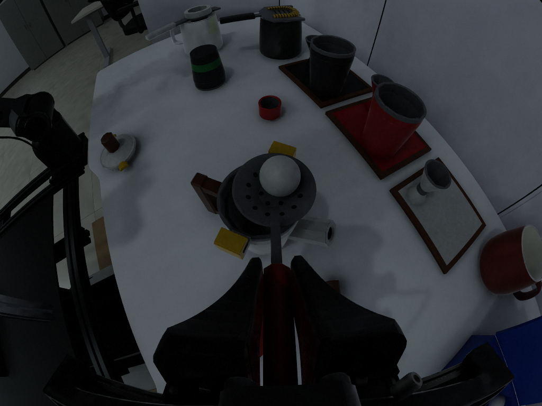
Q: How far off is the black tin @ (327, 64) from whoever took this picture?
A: 29.6 cm
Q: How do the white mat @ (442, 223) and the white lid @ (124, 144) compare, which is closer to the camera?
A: the white mat
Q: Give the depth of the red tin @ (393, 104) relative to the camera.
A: 27.6 cm
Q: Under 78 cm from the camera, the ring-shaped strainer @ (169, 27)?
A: yes
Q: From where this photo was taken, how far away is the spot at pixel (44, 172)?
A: 38.9 cm
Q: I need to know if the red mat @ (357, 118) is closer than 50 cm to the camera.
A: yes
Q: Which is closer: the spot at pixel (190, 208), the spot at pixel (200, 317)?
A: the spot at pixel (200, 317)
